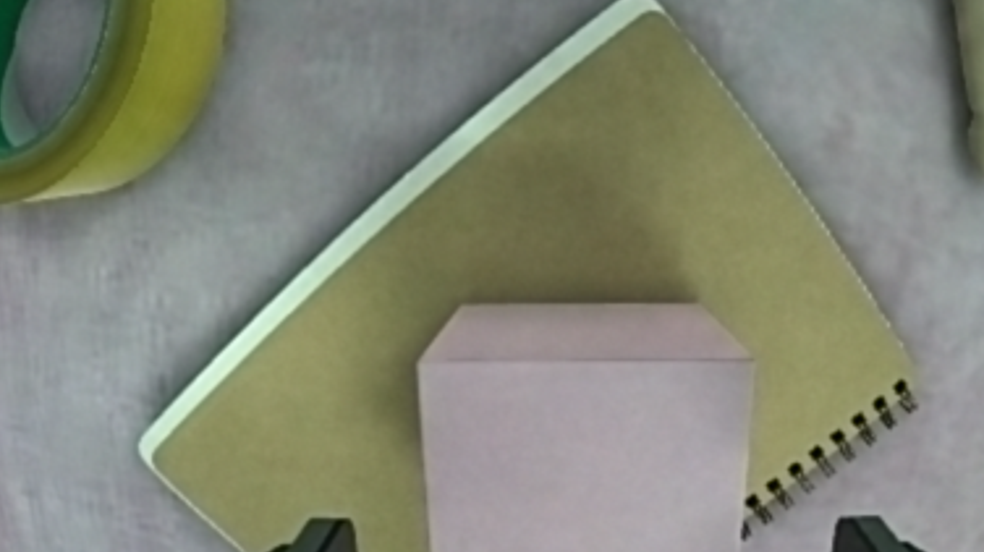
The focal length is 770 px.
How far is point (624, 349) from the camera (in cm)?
16.1
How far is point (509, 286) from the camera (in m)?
0.22
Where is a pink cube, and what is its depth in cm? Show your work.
Location: (553, 529)
Endpoints: (424, 474), (745, 474)
Apparent size = 745 - 424 = 321 px
Physical size ≈ 6.8 cm
Distance from the camera = focal length · physical size / apparent size = 770 · 6.8 / 321 = 16.3 cm
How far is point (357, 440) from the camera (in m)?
0.23
